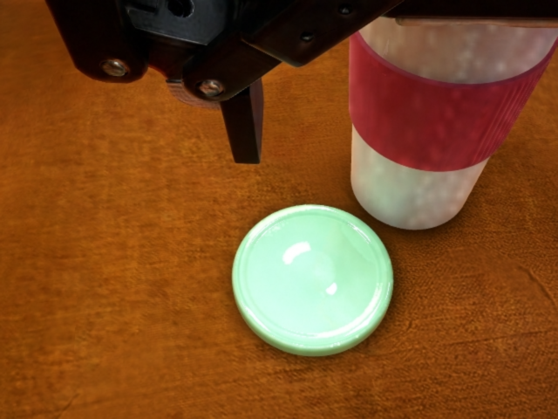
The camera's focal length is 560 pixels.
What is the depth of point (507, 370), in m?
0.28
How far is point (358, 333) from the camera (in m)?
0.28
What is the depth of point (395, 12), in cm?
9.5
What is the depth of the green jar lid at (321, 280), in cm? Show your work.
Real size ~ 8.4 cm
Edges: (231, 280), (393, 280)
Size in pixels = 393 - 231 = 162 px
Distance from the camera = focal length * real size / size in pixels = 560 * 8.4 / 162 = 29.0 cm
